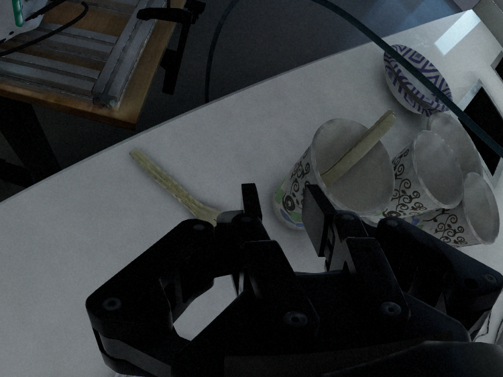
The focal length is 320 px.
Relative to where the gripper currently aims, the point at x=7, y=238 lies 23.7 cm left and 7.8 cm down.
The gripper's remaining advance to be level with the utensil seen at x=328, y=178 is 13.0 cm.
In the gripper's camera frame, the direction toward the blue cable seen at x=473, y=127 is up.
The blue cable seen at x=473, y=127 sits 26.0 cm from the camera.
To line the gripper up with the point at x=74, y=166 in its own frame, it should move 18.0 cm left and 2.8 cm down.
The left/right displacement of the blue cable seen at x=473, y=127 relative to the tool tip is 23.2 cm right.
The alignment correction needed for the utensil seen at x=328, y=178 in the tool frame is 7.4 cm right and 3.7 cm down.
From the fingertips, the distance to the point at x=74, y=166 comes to 22.6 cm.
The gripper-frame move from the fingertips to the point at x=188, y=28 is 8.6 cm left, 12.4 cm up and 39.0 cm forward.
